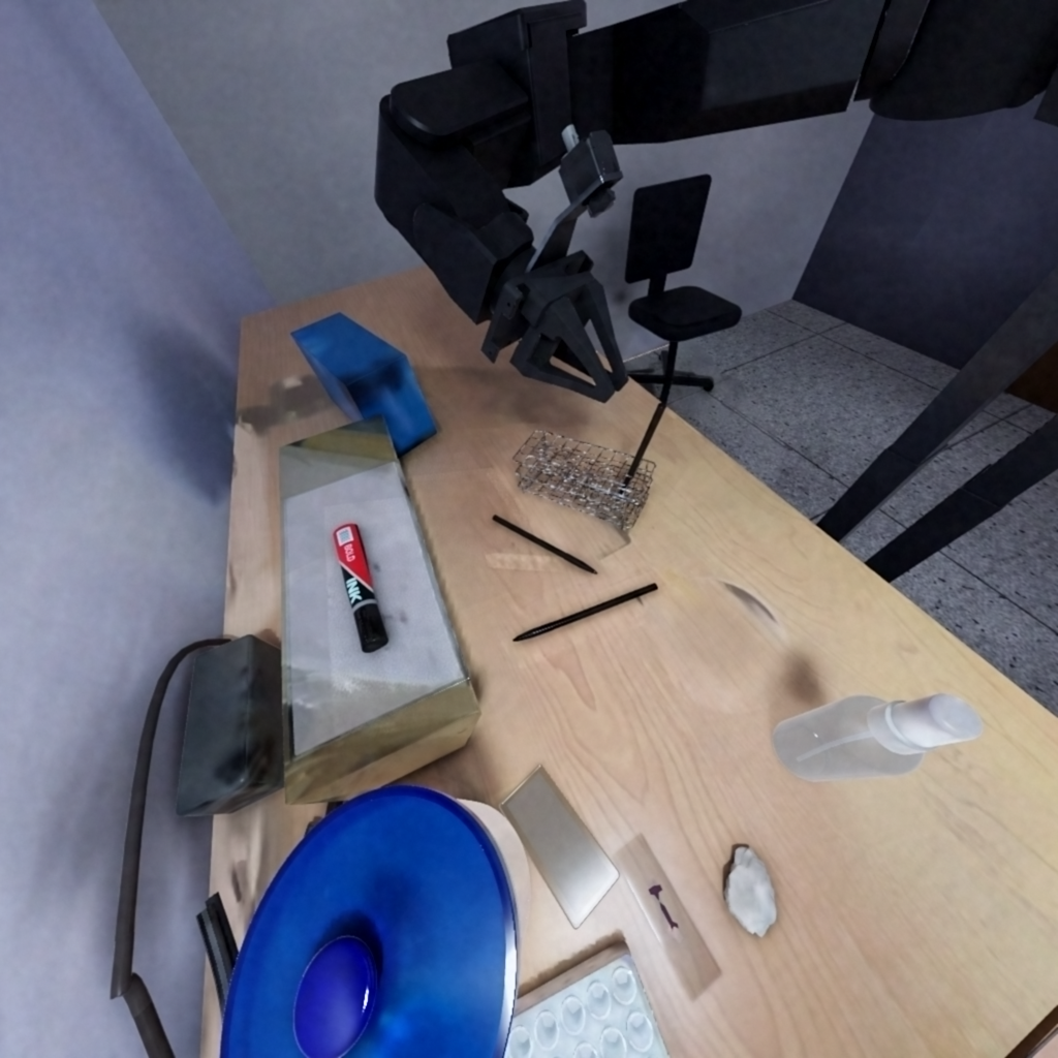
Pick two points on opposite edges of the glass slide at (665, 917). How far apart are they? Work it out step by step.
Real span ≈ 2.6 cm
Edge pixels: (651, 925), (685, 907)
Span in pixels = √((685 − 651)² + (925 − 907)²) = 38 px
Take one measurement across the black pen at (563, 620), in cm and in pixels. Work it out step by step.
Real span ≈ 15.6 cm
Edge pixels: (512, 640), (658, 585)
Span in pixels = √((658 − 512)² + (640 − 585)²) = 156 px
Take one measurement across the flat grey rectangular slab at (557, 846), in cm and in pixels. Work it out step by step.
Real span ≈ 4.4 cm
Edge pixels: (533, 864), (586, 826)
Span in pixels = √((586 − 533)² + (864 − 826)²) = 65 px
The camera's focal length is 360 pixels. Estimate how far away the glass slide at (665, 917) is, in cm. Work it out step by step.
Depth = focal length × real span / span in pixels = 360 × 2.6 / 38 = 24.6 cm
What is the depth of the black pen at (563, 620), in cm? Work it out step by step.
Depth = focal length × real span / span in pixels = 360 × 15.6 / 156 = 36.0 cm
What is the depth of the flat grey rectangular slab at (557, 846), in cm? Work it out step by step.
Depth = focal length × real span / span in pixels = 360 × 4.4 / 65 = 24.4 cm
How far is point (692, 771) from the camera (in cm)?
28.3
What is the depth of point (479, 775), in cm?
29.5
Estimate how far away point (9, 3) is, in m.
0.52
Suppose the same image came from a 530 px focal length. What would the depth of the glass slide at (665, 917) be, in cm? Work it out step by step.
Depth = focal length × real span / span in pixels = 530 × 2.6 / 38 = 36.3 cm
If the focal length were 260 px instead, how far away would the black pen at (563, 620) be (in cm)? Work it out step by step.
Depth = focal length × real span / span in pixels = 260 × 15.6 / 156 = 26.0 cm
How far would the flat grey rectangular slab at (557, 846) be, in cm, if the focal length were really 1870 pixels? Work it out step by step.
Depth = focal length × real span / span in pixels = 1870 × 4.4 / 65 = 126.6 cm
